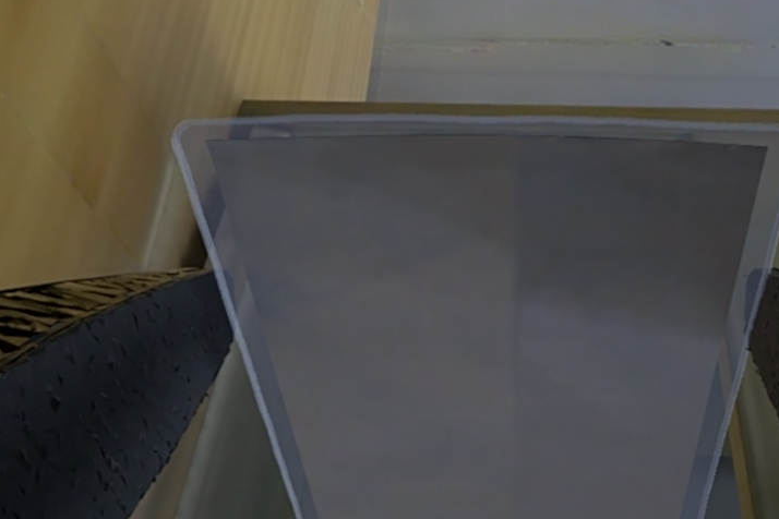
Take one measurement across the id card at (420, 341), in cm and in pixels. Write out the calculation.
True size ≈ 7.5 cm
Endpoints: (237, 340), (748, 345)
Apparent size = √((748 - 237)² + (345 - 340)²) = 511 px
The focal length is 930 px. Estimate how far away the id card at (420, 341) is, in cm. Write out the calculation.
Depth = focal length · true size / apparent size = 930 · 7.5 / 511 = 13.6 cm
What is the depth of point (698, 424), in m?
0.149
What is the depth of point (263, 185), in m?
0.116
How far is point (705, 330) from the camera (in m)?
0.133
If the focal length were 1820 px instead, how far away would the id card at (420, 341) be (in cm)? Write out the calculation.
Depth = focal length · true size / apparent size = 1820 · 7.5 / 511 = 26.7 cm
